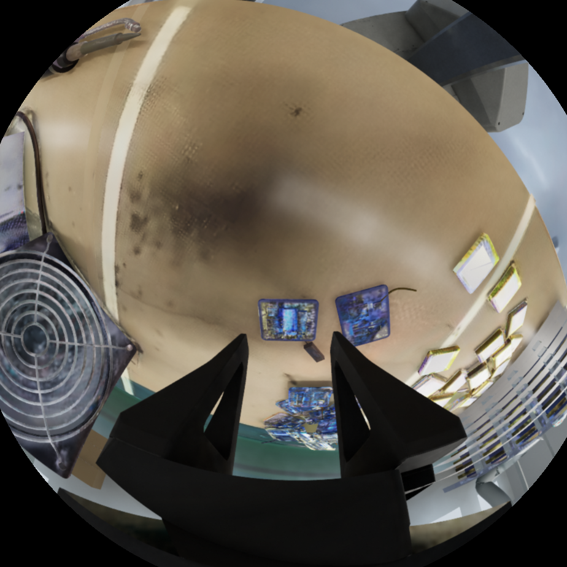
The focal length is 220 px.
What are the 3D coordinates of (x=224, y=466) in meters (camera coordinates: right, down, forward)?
(-0.025, 0.074, 0.066)

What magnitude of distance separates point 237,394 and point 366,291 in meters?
0.082

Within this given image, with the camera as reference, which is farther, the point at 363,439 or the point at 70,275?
the point at 70,275

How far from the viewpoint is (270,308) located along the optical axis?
116 millimetres

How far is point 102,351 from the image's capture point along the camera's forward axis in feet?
0.370

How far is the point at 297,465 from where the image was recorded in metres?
0.296

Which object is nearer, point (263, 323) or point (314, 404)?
point (263, 323)

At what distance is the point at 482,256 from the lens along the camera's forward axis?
92mm

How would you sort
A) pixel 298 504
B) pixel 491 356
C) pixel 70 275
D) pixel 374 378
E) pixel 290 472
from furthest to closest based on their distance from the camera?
pixel 290 472, pixel 491 356, pixel 70 275, pixel 374 378, pixel 298 504

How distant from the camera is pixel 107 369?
11.7cm

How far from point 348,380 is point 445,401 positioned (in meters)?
0.205

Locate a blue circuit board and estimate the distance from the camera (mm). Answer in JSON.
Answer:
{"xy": [297, 326], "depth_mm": 121}

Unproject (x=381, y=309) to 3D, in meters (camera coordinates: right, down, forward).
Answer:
(0.056, 0.015, 0.115)

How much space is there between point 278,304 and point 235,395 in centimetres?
5.2

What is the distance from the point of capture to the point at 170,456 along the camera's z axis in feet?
0.114

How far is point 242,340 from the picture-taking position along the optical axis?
0.100 m

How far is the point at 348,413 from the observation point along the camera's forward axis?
0.270 feet

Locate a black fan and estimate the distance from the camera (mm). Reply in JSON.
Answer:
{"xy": [65, 379], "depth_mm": 78}

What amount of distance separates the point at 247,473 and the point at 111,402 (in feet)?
1.062
